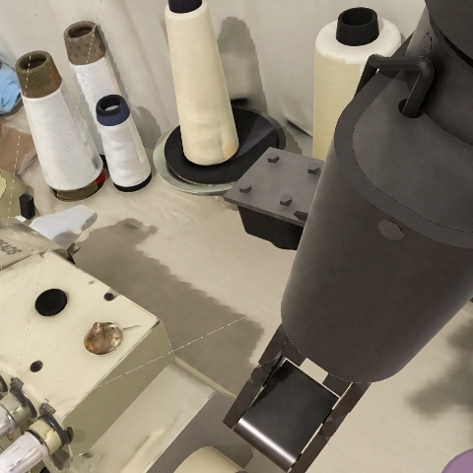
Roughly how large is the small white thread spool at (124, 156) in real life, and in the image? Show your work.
True size ≈ 12.0 cm
Edges: (105, 96), (136, 191)
Size in pixels = sqrt((136 - 105)^2 + (191 - 96)^2) = 100 px
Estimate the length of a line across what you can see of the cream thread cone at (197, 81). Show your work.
True size ≈ 4.3 cm
Edges: (174, 85), (224, 77)
Size in pixels = sqrt((224 - 174)^2 + (85 - 77)^2) = 51 px
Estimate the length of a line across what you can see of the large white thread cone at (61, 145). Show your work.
True size ≈ 18.3 cm
Edges: (20, 56), (86, 198)
Size in pixels = sqrt((86 - 20)^2 + (198 - 56)^2) = 157 px
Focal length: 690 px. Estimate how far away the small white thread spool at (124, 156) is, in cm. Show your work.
Depth = focal length * true size / size in pixels = 690 * 12.0 / 100 = 82.8 cm
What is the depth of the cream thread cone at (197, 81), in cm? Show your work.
Depth = focal length * true size / size in pixels = 690 * 4.3 / 51 = 58.2 cm
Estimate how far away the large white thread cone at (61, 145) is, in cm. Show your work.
Depth = focal length * true size / size in pixels = 690 * 18.3 / 157 = 80.4 cm
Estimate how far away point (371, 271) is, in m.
0.15
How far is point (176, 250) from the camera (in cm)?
76.0
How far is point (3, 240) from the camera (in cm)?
53.9
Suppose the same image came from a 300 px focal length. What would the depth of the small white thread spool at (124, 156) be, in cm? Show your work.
Depth = focal length * true size / size in pixels = 300 * 12.0 / 100 = 36.0 cm
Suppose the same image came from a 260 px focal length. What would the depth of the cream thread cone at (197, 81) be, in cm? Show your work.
Depth = focal length * true size / size in pixels = 260 * 4.3 / 51 = 21.9 cm
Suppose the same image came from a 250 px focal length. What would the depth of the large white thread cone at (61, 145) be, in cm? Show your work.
Depth = focal length * true size / size in pixels = 250 * 18.3 / 157 = 29.1 cm
